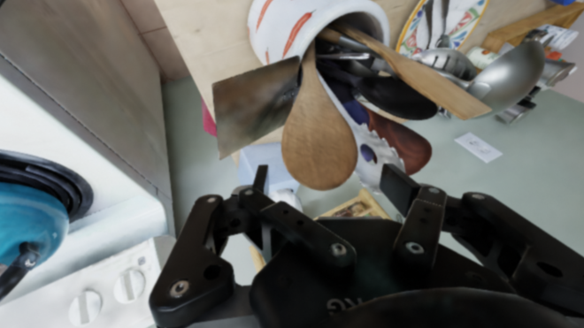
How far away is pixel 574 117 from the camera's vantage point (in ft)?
2.482

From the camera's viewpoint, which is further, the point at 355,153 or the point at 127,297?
the point at 127,297

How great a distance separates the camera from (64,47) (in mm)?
380

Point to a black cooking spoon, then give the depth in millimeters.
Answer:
[397, 95], 274 millimeters

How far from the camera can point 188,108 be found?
99.1cm

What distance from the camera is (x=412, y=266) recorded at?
0.069m

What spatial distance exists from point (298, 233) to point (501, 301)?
2.04 inches

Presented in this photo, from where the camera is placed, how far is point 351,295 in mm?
65

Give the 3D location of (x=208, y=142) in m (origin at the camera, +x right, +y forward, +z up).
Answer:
(-0.350, 0.839, 0.090)

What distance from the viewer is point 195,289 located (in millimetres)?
62

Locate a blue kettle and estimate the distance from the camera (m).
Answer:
(16, 240), 0.302 m

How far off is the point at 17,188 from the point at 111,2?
844mm

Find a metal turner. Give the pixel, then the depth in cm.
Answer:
[243, 110], 18.1 cm

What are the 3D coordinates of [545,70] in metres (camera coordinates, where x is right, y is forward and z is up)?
(0.675, 0.580, 0.254)

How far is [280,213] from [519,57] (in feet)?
0.944

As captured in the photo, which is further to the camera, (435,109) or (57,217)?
(57,217)

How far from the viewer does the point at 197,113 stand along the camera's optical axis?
3.147 feet

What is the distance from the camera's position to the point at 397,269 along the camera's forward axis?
74 mm

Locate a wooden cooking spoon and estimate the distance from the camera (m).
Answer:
[304, 143], 0.181 m

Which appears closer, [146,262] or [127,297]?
[127,297]

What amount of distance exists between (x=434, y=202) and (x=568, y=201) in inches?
32.42
